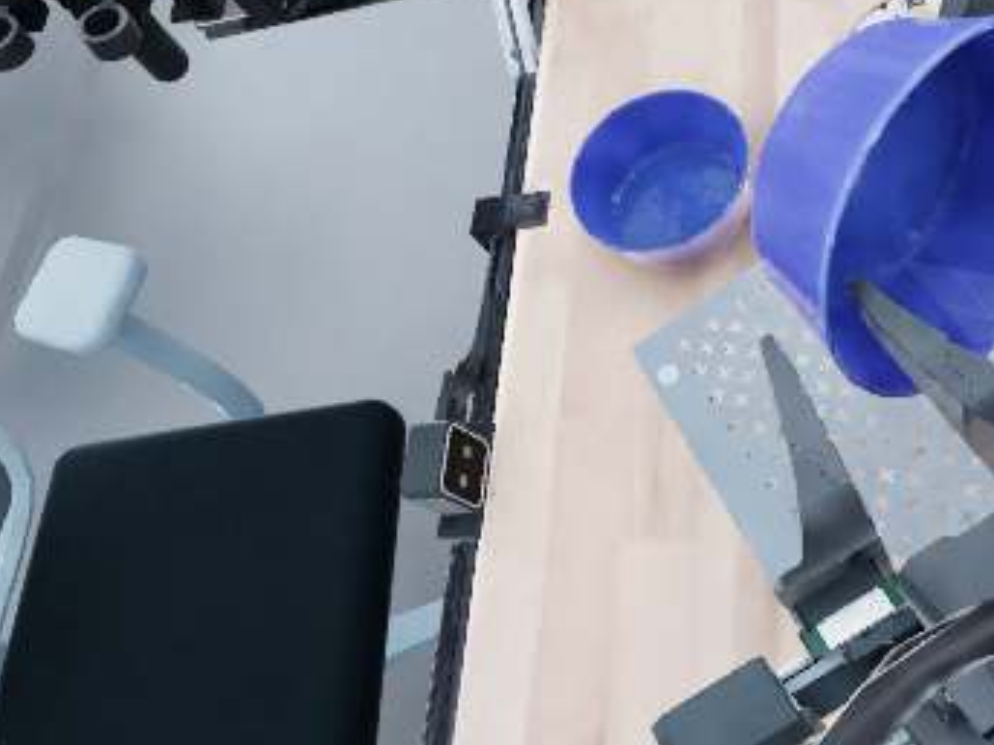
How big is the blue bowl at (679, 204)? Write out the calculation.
Physical size ≈ 11.6 cm
Opposite edges: (568, 179), (747, 179)
Size in pixels = 747 - 568 = 179 px
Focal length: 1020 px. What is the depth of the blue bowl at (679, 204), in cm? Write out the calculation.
Depth = focal length · physical size / size in pixels = 1020 · 11.6 / 179 = 66.1 cm
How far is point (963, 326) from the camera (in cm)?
33.8
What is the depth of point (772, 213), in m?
0.290
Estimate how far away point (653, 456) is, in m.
0.601
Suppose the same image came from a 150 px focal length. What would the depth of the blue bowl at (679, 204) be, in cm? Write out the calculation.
Depth = focal length · physical size / size in pixels = 150 · 11.6 / 179 = 9.7 cm
